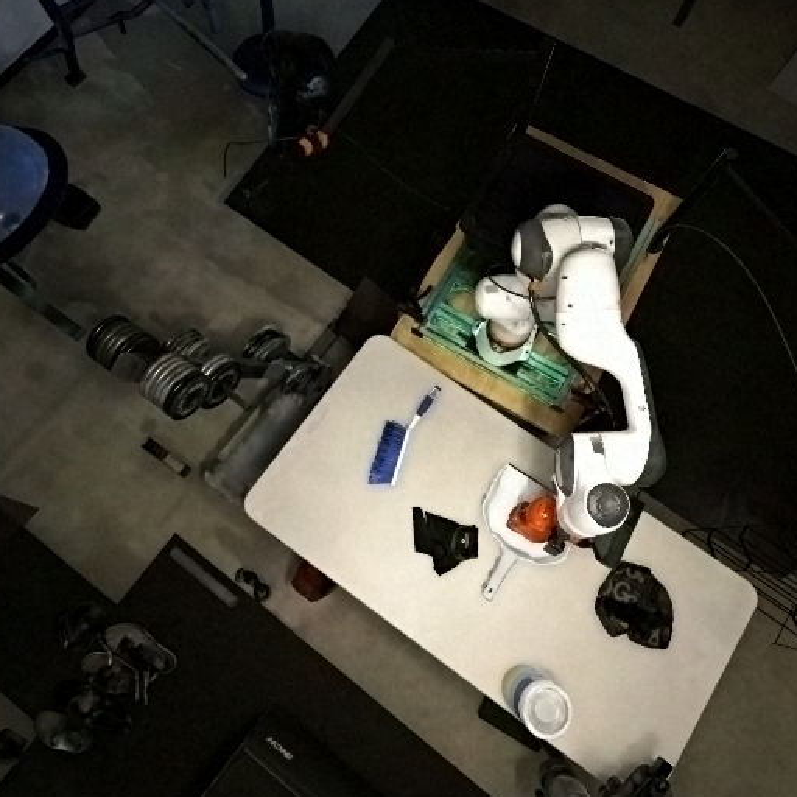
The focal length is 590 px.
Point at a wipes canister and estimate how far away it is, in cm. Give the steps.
Location: (517, 677)
Endpoints: (509, 708), (533, 666)
Size in the image = √((533 - 509)² + (708 - 666)²) = 48 px
Actual size ≈ 11.1 cm
Depth = focal length × actual size / size in the image = 590 × 11.1 / 48 = 136.4 cm
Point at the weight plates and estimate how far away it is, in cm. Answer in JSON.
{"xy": [223, 388], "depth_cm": 163.1}
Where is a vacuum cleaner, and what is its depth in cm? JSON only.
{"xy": [568, 789], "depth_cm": 128.8}
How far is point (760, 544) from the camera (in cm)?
237.5
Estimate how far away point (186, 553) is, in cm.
229.6
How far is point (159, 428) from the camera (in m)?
2.431
